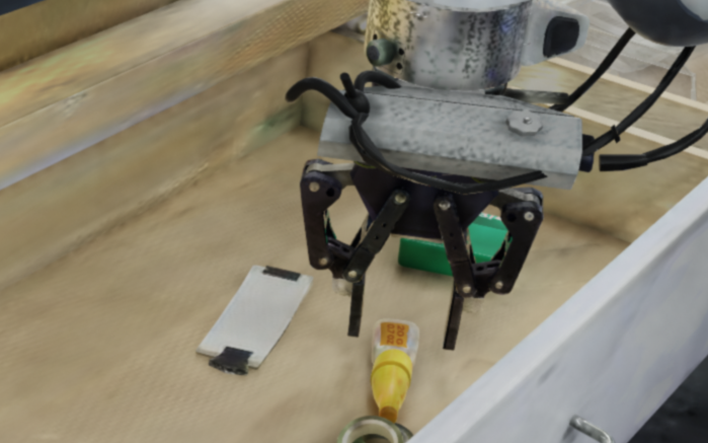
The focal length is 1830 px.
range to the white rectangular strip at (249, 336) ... 1098 millimeters
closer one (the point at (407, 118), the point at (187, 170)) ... the point at (407, 118)
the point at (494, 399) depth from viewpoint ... 879 millimeters
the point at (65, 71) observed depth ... 1044 millimeters
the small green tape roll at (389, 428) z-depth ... 988 millimeters
